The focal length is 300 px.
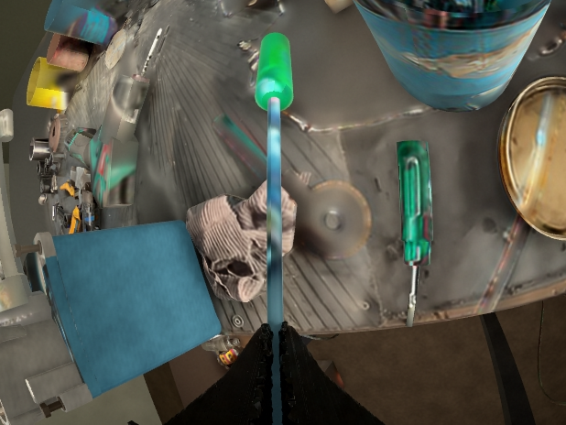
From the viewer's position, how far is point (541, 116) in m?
0.153

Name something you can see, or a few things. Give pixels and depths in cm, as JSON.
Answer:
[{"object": "green screwdriver", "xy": [416, 248], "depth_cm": 19.6}, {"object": "cordless drill", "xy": [119, 152], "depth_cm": 33.8}, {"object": "yellow tub", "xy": [57, 97], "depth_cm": 45.8}]

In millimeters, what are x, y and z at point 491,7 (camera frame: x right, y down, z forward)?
(153, -152, 146)

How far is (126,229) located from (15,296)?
0.412ft

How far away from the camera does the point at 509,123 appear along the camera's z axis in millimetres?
167

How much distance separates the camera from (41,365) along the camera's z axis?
0.149m

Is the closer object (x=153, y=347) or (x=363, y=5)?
(x=363, y=5)

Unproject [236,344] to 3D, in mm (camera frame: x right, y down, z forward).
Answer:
(-269, 765, 1606)

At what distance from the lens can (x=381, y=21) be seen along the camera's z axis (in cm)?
10.9

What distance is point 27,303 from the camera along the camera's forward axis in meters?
0.169

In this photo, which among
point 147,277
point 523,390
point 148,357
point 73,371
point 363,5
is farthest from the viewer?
point 523,390

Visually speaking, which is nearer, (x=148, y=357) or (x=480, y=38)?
(x=480, y=38)

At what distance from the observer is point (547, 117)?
15.1 centimetres

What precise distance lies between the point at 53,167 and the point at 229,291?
0.514 m

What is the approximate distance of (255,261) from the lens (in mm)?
243

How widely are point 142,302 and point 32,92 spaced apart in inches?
23.07

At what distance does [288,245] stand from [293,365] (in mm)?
171

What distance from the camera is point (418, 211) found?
0.193m
